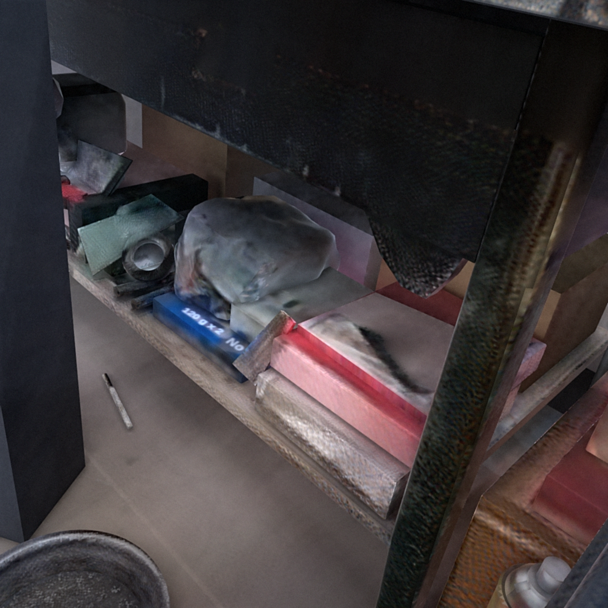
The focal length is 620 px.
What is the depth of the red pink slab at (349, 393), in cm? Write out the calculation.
Physical size ≈ 4.6 cm
Opposite edges: (335, 413), (360, 379)
Size in the image = √((360 - 335)² + (413 - 379)²) = 42 px
Distance = focal length · physical size / size in the image = 620 · 4.6 / 42 = 67.9 cm
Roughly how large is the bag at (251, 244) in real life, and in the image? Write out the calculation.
Physical size ≈ 21.5 cm
Opposite edges: (174, 280), (309, 218)
Size in the image = √((309 - 174)² + (280 - 218)²) = 149 px
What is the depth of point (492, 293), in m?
0.443
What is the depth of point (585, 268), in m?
0.817
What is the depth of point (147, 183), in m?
1.038
